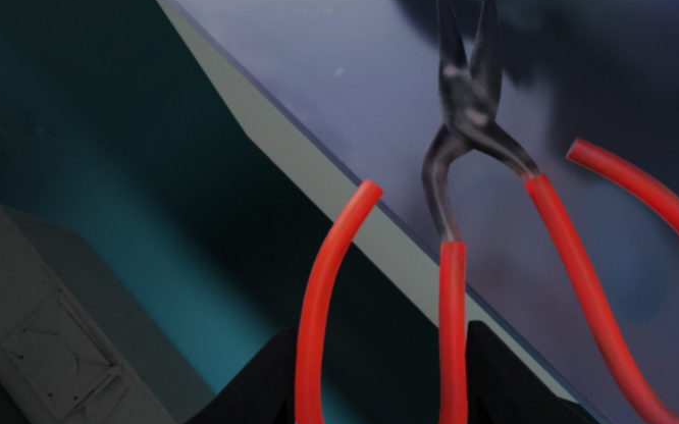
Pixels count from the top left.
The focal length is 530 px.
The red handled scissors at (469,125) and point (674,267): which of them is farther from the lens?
point (674,267)
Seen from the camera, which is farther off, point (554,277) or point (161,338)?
point (161,338)
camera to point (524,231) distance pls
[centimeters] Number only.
21.0
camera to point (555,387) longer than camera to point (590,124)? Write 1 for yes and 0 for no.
1
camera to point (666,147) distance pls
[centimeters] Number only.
21.3
